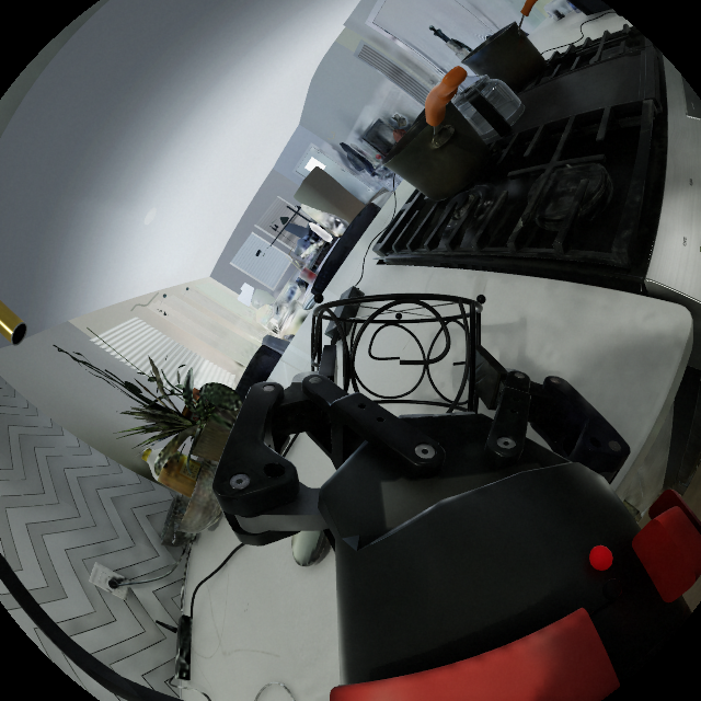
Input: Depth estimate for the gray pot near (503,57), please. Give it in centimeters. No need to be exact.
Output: About 34cm from the camera.
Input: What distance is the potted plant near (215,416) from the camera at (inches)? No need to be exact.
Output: That's 25in.
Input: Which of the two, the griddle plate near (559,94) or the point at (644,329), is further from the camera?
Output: It would be the griddle plate near (559,94).
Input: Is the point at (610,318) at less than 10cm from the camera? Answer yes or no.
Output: No
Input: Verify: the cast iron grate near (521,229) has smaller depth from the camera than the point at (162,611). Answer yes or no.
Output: Yes
